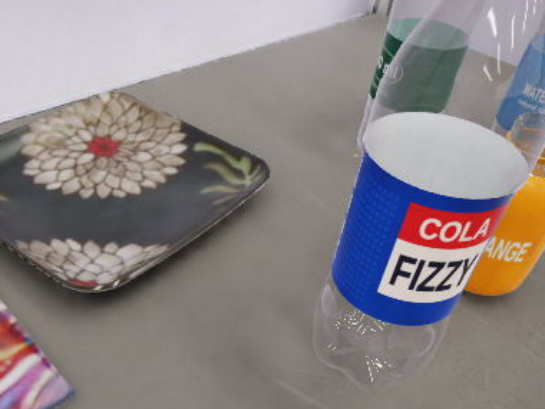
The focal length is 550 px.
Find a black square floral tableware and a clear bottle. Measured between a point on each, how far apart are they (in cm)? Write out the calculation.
Black square floral tableware: at (46, 195), depth ≈ 42.1 cm
Clear bottle: at (459, 81), depth ≈ 18.9 cm
Offset in the image plane ≈ 20.8 cm
Depth offset = 42.1 - 18.9 = 23.2 cm
Total distance = √(offset in the image plane² + depth offset²) = √(20.8² + 23.2²) = 31.2 cm
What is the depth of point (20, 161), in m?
0.44
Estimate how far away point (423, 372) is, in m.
0.33
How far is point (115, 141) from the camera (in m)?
0.48
